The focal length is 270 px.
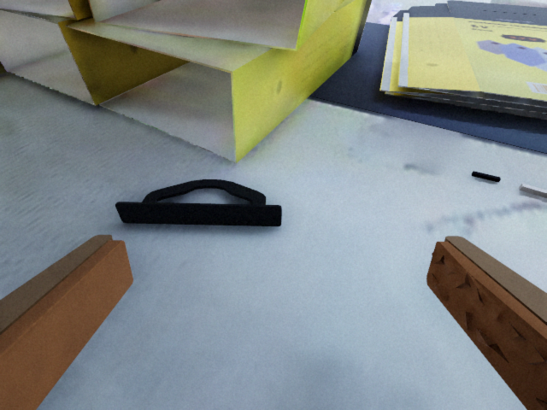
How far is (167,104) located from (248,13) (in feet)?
0.23

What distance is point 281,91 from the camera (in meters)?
0.14

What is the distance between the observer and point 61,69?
20.8cm

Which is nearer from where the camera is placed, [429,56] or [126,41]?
[126,41]

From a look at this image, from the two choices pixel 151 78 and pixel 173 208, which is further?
pixel 151 78

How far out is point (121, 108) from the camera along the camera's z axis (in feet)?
0.56

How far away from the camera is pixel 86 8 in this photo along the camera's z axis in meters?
0.14

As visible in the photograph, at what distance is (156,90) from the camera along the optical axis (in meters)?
0.18

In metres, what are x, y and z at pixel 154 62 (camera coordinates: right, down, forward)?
(-0.084, -0.100, 0.192)

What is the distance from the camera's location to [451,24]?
0.812ft

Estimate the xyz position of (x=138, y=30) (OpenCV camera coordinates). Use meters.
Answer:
(-0.066, -0.085, 0.133)

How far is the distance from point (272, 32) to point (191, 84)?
0.277 ft

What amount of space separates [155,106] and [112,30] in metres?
0.04

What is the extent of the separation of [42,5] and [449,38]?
0.931 feet

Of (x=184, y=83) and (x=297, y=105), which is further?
(x=184, y=83)

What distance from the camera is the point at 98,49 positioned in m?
0.16

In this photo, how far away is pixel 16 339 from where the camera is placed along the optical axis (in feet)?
0.12
